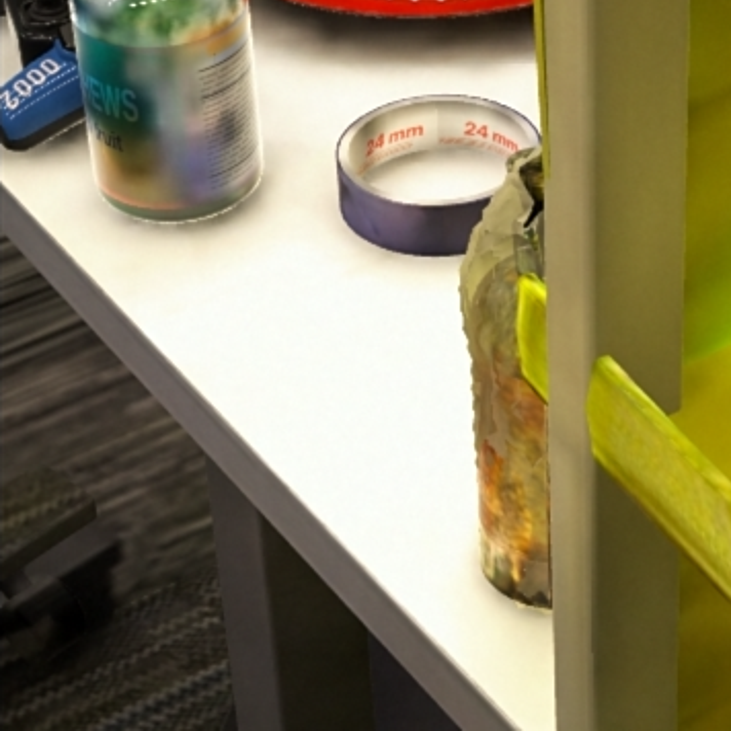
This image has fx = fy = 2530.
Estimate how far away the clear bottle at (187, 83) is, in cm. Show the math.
Actual span ≈ 7.1 cm
Opposite edges: (82, 95), (254, 76)
Span in pixels = √((254 - 82)² + (95 - 76)²) = 173 px
Depth = focal length · actual span / span in pixels = 2530 · 7.1 / 173 = 103.8 cm
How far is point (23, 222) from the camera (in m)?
1.08
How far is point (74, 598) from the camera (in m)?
1.87
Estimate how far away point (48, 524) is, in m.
1.88
